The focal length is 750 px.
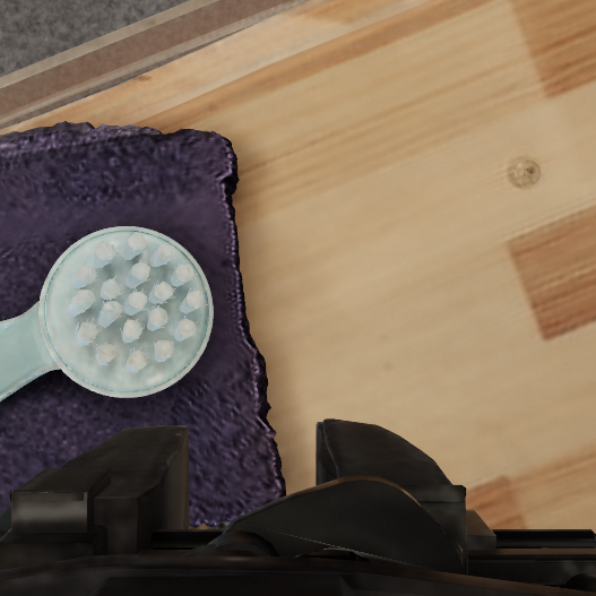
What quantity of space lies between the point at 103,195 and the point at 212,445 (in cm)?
7.1

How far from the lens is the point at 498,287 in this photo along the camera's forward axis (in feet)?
0.682

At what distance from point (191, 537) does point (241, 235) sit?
0.112 meters

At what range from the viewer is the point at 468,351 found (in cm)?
20.9

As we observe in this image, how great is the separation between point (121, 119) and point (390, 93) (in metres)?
0.073

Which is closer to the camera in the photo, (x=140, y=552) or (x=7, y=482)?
(x=140, y=552)

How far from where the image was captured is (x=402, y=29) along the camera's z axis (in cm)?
20.3

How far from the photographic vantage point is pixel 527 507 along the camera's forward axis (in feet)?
0.696

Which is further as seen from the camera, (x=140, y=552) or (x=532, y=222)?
(x=532, y=222)

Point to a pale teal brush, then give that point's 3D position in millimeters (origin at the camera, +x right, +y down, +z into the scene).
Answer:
(138, 328), at (-36, 7, 171)

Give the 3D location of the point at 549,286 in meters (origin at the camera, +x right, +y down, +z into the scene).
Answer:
(0.069, -0.003, 0.208)

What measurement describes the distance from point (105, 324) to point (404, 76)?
10.3 centimetres

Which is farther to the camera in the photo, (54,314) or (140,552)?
(54,314)

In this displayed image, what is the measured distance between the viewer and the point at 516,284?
208mm

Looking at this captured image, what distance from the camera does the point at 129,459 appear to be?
118 millimetres

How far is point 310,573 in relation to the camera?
0.080m

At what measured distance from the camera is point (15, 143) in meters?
0.193

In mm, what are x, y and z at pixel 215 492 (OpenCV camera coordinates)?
(-22, 51, 200)
